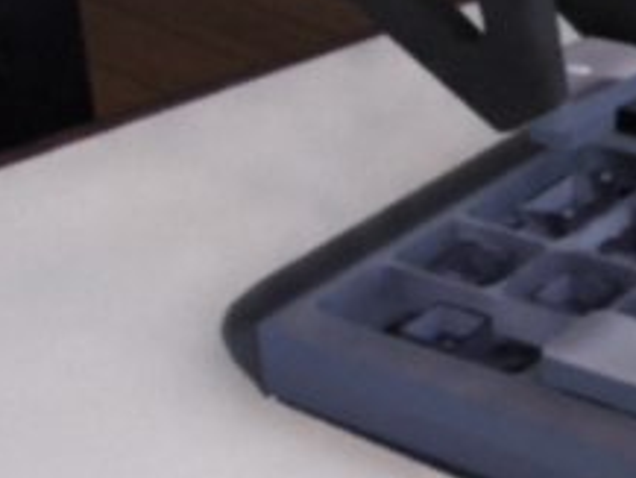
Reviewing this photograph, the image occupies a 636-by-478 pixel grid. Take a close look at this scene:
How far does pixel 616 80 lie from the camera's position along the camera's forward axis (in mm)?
271

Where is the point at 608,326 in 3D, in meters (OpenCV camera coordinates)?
(0.041, 0.012, 0.235)

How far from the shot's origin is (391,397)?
240 millimetres

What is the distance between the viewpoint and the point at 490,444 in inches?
9.06

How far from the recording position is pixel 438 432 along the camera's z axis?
23.7cm

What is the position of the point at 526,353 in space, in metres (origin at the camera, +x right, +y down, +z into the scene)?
(0.031, 0.017, 0.251)

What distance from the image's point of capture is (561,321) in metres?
0.247

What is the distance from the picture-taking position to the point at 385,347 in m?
0.245

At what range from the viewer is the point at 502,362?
24.9 cm

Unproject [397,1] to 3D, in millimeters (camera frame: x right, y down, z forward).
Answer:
(12, -37, 265)

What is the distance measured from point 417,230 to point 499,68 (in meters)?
0.034

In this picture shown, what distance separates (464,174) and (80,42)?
425 mm

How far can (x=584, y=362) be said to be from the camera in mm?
227

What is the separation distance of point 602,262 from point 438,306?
0.092 ft

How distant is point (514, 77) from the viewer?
0.258m
